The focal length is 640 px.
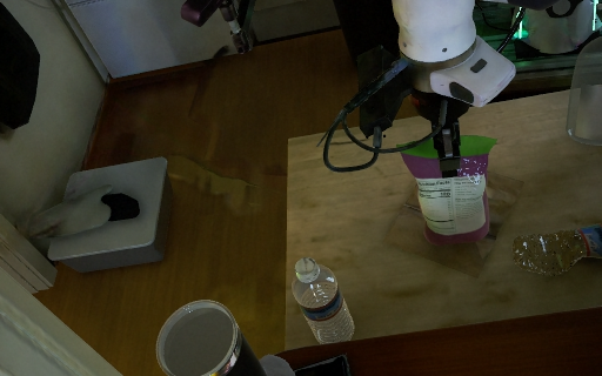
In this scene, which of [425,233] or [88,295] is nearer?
[425,233]

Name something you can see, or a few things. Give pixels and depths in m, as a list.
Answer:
- crushed water bottle (539,254): 0.952 m
- grey box (126,257): 2.267 m
- clear water bottle (315,306): 0.855 m

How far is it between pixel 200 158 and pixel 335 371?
75.49 inches

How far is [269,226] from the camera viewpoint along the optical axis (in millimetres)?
2292

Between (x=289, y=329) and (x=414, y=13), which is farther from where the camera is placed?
(x=289, y=329)

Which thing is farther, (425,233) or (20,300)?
(425,233)

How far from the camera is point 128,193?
7.651ft

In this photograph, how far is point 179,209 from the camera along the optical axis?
2.449 meters

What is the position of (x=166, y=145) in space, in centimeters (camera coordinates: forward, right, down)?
(269.9, -57.0, -18.2)

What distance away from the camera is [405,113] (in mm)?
2479

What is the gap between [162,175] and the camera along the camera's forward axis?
2346mm

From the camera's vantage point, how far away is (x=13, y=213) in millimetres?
2224

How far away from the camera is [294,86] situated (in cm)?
273.6

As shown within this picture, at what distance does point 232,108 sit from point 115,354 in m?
1.138

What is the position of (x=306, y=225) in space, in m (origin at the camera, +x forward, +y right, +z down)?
(1.126, 0.009, 0.065)

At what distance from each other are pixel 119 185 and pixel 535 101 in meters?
1.636

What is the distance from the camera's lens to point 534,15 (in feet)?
4.294

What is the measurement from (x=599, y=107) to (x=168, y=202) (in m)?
1.727
